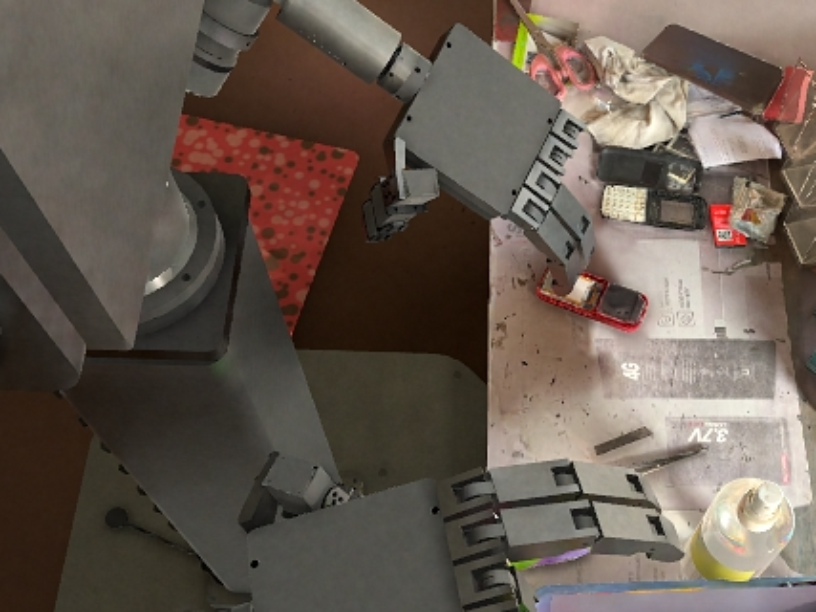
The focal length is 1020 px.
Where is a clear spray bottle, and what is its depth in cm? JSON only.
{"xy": [742, 546], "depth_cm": 81.2}
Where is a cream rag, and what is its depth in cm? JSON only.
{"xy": [652, 115], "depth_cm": 113.6}
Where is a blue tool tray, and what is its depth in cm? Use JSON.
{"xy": [687, 611], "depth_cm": 90.0}
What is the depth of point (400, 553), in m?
0.599
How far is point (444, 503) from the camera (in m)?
0.608
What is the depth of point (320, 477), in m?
0.627
